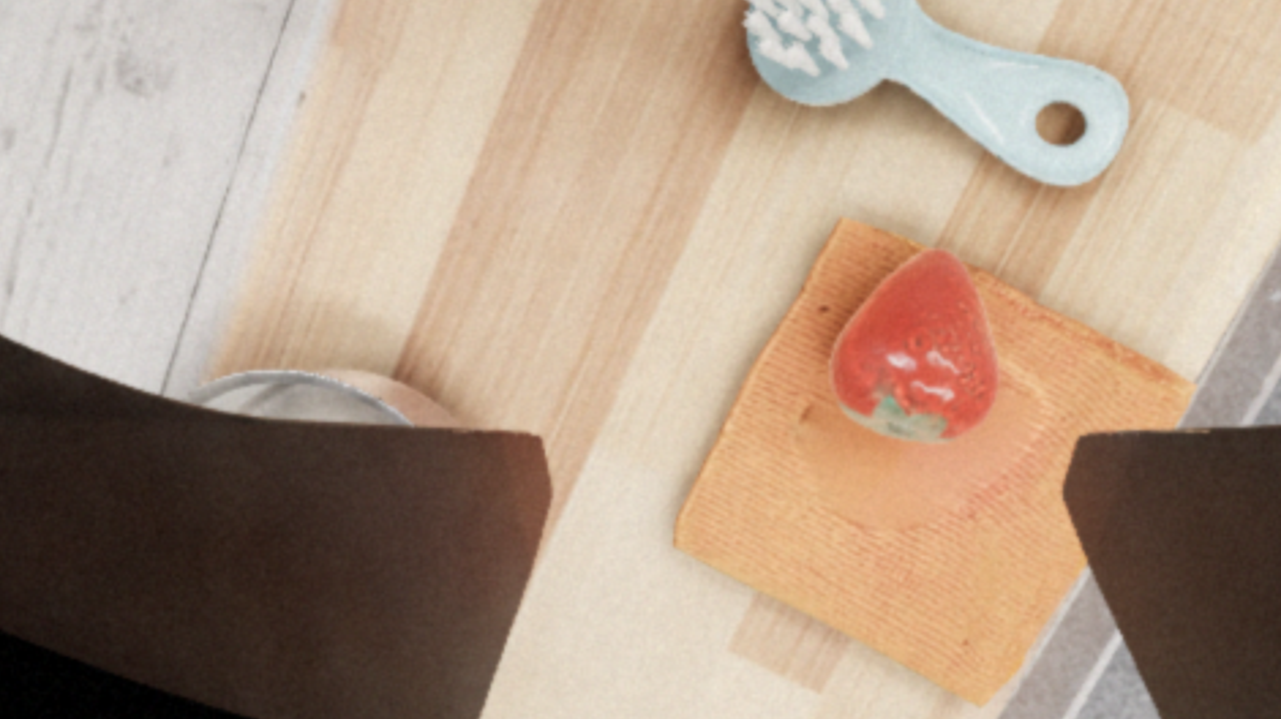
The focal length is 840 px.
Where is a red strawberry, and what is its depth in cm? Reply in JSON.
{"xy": [906, 388], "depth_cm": 18.2}
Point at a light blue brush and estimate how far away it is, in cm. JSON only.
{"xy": [843, 9], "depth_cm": 19.0}
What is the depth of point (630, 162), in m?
0.225
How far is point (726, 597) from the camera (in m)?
0.244
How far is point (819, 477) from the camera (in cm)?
22.8
